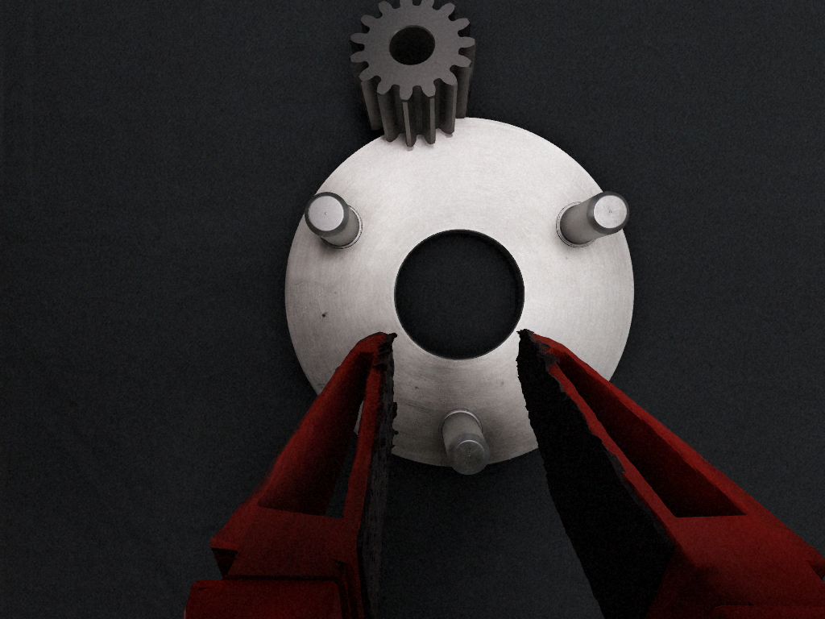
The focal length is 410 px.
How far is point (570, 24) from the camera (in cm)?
16.3
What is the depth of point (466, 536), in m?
0.17
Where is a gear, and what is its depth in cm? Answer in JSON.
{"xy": [412, 86], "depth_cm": 13.1}
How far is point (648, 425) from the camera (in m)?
0.06
